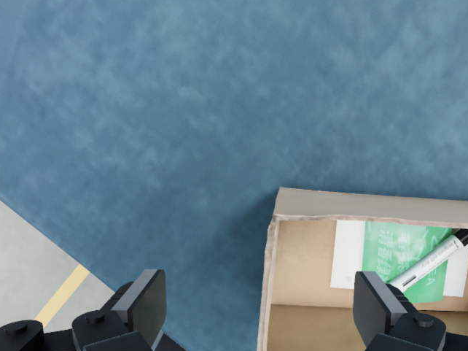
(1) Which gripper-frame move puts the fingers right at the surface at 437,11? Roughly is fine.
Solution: Right by 0.17 metres, up by 0.17 metres and forward by 0.25 metres
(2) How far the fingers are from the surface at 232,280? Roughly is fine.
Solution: Roughly 0.27 metres
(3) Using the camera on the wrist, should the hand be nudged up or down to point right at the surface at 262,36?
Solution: Up
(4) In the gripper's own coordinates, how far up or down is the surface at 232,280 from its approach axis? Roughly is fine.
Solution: Down by 0.10 metres
